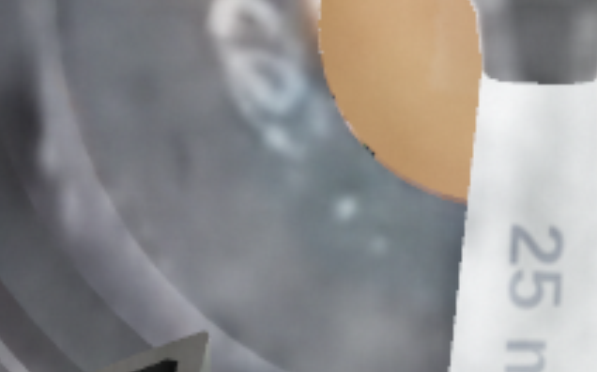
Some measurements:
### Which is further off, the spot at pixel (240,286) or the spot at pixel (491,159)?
the spot at pixel (240,286)

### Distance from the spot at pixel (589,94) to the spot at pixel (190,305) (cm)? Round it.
5 centimeters

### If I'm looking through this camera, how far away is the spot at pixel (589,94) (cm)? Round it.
11 centimeters

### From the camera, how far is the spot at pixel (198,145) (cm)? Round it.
13 centimeters

